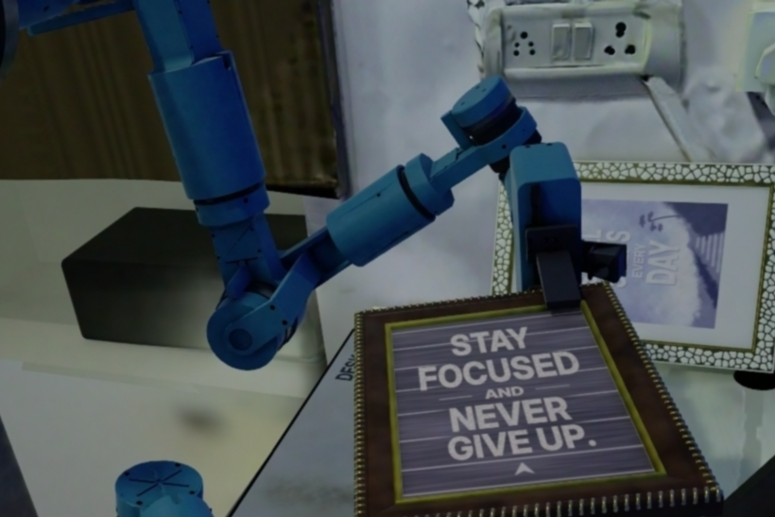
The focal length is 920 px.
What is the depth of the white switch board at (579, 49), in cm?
106.3
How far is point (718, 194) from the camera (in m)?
1.092
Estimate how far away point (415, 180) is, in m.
0.903
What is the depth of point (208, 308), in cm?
164.0
